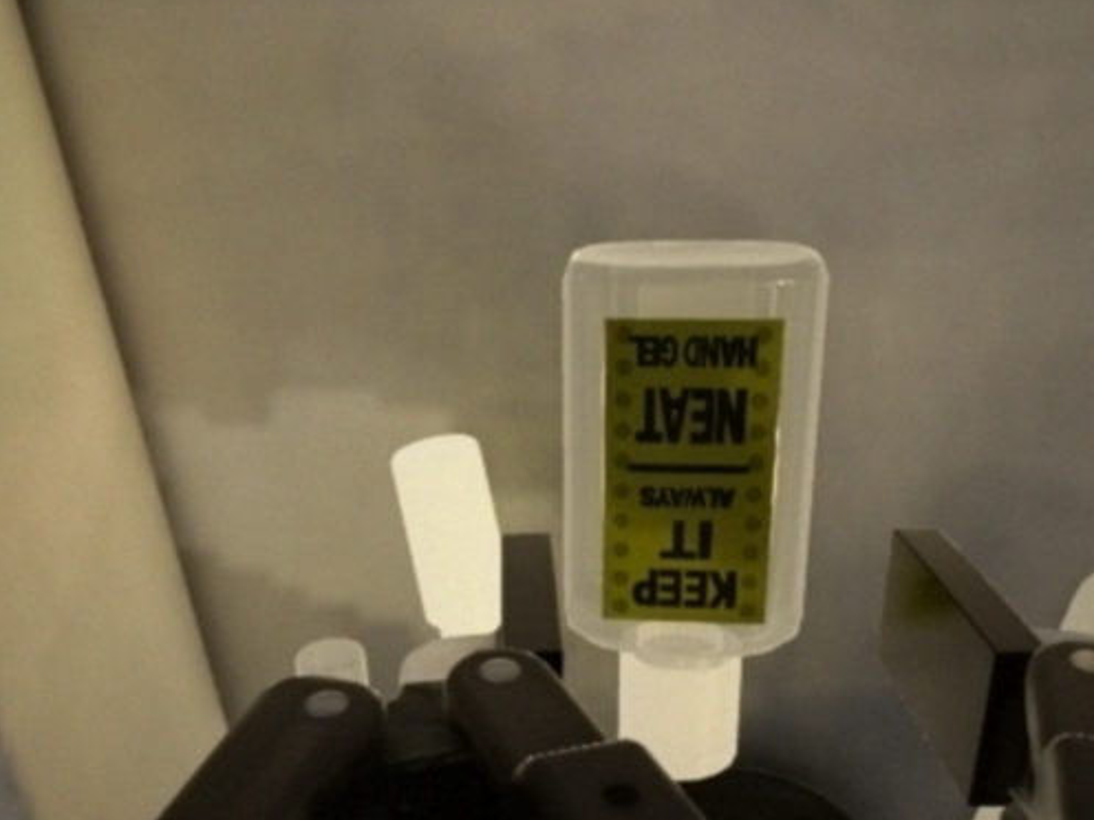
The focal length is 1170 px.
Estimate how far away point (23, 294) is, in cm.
19.8
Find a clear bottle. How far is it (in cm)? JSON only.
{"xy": [704, 505], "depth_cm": 19.3}
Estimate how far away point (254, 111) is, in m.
0.210
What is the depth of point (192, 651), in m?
0.245
